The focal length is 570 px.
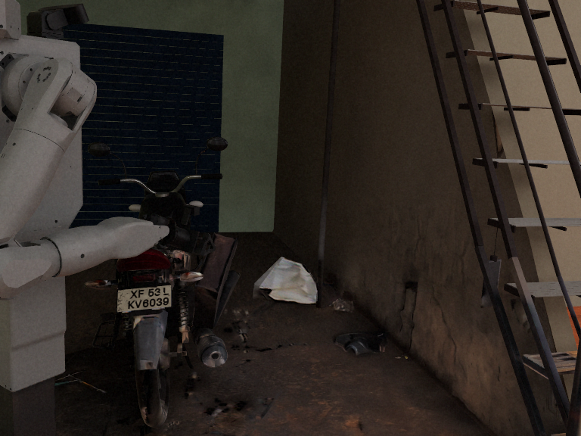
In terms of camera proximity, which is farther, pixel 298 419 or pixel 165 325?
pixel 298 419

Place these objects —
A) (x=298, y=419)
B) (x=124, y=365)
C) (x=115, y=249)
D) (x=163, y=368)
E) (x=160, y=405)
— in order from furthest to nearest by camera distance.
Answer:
(x=124, y=365) → (x=298, y=419) → (x=163, y=368) → (x=160, y=405) → (x=115, y=249)

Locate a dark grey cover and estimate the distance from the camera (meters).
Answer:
(347, 340), 3.491 meters

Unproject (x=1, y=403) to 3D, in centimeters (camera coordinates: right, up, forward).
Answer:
(-77.6, -49.6, 152.5)

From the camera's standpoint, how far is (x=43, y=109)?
121.2 centimetres

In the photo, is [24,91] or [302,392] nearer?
[24,91]

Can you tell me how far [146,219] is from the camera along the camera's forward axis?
5.022 ft

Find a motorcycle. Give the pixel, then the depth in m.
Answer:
(165,305), 2.202 m

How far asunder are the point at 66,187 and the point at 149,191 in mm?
1872

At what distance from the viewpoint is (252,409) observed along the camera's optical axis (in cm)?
272.4

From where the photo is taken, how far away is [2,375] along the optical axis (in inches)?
57.77

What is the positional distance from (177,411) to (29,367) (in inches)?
51.68

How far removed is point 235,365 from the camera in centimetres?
318.6

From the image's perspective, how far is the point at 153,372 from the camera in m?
2.249

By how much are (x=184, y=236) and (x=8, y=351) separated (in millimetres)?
531

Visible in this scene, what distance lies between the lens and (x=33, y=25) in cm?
144.2

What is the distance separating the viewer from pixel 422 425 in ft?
8.735

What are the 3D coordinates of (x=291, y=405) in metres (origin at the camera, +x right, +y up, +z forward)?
(0.006, -0.916, 2.784)

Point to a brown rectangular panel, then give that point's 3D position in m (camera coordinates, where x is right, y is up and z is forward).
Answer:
(206, 288), at (-0.354, -0.299, 2.408)

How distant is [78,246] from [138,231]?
0.581 ft
